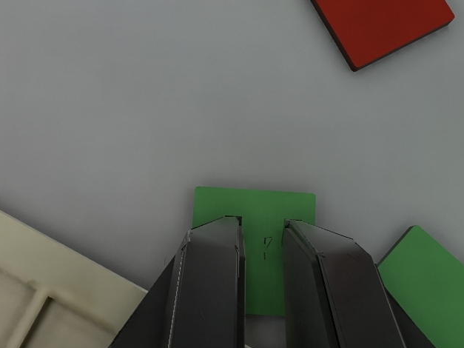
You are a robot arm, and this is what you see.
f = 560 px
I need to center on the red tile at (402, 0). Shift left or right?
right
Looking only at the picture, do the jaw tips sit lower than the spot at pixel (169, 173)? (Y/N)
Y
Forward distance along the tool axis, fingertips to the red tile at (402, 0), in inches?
about 1.4 inches
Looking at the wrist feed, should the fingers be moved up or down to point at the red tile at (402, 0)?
up
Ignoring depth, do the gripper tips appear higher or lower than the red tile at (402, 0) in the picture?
lower
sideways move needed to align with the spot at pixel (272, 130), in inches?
right 0.1 inches
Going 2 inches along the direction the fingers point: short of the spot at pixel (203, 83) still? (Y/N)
N
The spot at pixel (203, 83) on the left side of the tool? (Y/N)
Y
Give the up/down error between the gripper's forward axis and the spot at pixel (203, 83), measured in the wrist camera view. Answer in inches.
up 0.8 inches
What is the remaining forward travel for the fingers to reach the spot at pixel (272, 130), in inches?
about 0.8 inches
